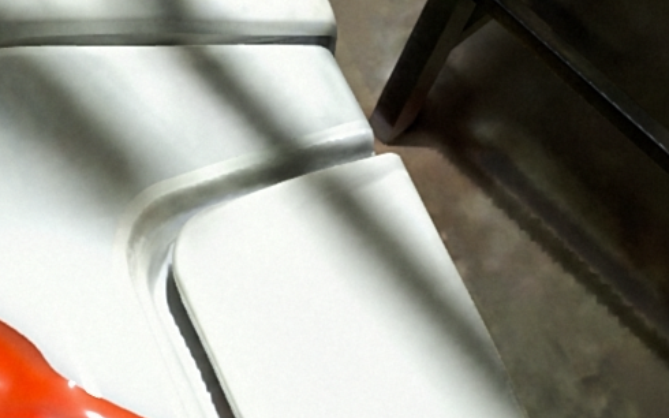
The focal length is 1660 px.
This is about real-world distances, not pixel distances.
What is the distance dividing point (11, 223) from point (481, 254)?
1044 millimetres

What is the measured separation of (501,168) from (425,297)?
0.999 meters

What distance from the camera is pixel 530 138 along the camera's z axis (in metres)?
1.647

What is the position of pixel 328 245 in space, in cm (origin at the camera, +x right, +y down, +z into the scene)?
(-0.2, 1.4, 63.0)

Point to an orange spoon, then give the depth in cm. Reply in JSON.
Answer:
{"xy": [2, 358], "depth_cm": 54.4}

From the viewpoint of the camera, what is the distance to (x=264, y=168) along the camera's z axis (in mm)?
646

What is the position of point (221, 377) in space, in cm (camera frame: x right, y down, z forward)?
(-3.9, 5.8, 56.8)

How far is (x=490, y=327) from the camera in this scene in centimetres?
155.1

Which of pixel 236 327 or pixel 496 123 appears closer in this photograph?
pixel 236 327

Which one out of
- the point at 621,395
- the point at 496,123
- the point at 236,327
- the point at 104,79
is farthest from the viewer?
the point at 496,123

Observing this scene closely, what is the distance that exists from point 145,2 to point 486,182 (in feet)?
3.275

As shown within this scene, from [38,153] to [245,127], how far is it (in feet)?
0.309

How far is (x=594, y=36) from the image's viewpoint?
170.9 centimetres

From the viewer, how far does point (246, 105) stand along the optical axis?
0.658 meters

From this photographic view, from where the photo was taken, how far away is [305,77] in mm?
689

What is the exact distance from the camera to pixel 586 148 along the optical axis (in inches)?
64.85

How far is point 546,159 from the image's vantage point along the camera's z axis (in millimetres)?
1638

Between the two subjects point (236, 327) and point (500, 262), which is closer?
point (236, 327)

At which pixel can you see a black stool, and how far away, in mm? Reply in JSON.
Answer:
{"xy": [438, 28], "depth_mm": 1463}
